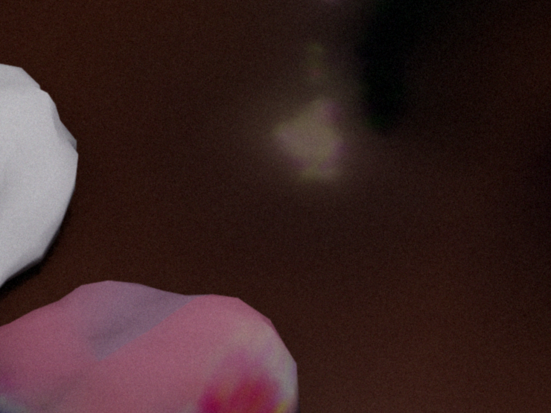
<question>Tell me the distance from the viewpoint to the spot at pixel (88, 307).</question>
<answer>Roughly 0.784 m.</answer>
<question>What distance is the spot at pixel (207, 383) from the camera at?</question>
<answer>Roughly 0.755 m.</answer>
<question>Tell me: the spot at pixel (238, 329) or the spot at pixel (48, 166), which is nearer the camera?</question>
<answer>The spot at pixel (238, 329).</answer>
